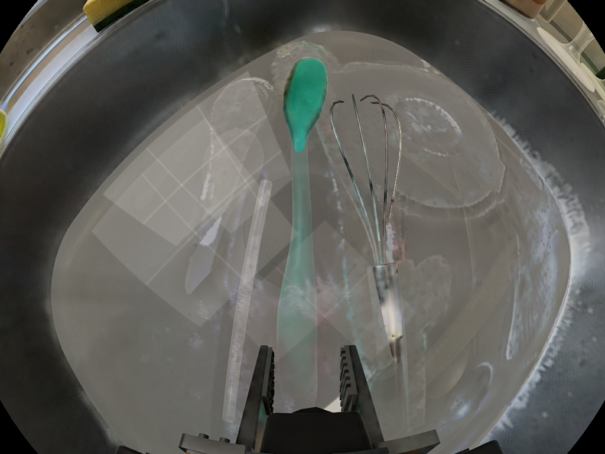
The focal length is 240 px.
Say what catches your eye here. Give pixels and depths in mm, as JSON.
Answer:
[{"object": "metal whisk", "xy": [386, 275], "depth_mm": 115}]

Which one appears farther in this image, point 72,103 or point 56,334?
point 56,334

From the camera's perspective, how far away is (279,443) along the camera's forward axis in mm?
35

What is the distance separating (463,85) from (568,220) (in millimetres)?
160

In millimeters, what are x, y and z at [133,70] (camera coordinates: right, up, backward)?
(-103, 95, -99)

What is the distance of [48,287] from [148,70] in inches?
7.17

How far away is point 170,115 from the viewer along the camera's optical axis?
14.5 centimetres

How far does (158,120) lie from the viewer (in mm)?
140

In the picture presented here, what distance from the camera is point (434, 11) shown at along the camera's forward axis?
0.388 feet

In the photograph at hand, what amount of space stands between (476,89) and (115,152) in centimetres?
29.2

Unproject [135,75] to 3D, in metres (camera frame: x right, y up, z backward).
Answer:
(-0.104, 0.094, -0.102)

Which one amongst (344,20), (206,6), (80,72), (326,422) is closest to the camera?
(326,422)

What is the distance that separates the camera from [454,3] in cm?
10.0

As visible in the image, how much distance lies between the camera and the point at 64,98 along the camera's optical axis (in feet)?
0.240

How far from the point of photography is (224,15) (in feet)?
0.364

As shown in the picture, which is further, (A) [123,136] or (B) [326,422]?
(A) [123,136]

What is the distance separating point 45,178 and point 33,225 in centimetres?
4.0

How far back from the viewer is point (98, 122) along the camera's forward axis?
4.06 inches
